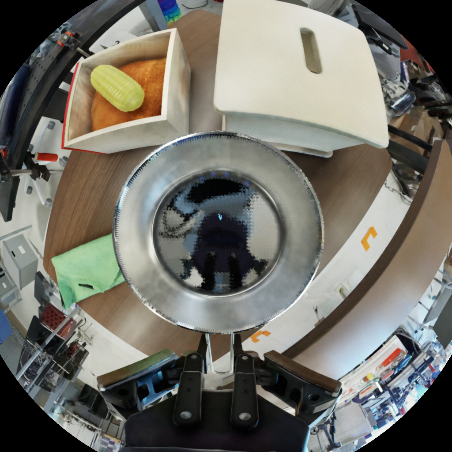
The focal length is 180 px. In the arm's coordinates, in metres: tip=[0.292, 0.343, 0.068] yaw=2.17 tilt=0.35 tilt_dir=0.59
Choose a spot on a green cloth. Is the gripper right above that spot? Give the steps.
Green cloth: at (82, 282)
Where the gripper would land: (223, 280)
Gap right in the picture: about -0.259 m
Gap up in the picture: about -0.019 m
Picture right, in the arm's axes = (cos(yaw), sin(yaw)) = (cos(2.17), sin(2.17)) = (-0.564, 0.826)
Picture up, in the arm's axes = (-sin(yaw), cos(yaw)) = (-0.826, -0.564)
Move = gap right * picture right + gap up * picture up = -0.259 * (-0.564, 0.826) + (-0.019) * (-0.826, -0.564) = (0.162, -0.203) m
Target = tip + move = (0.292, 0.343) + (0.162, -0.203) = (0.454, 0.140) m
Distance to move = sqrt(0.162^2 + (-0.203)^2) = 0.260 m
Lined up (within 0.02 m)? 0.260 >= 0.02, so no
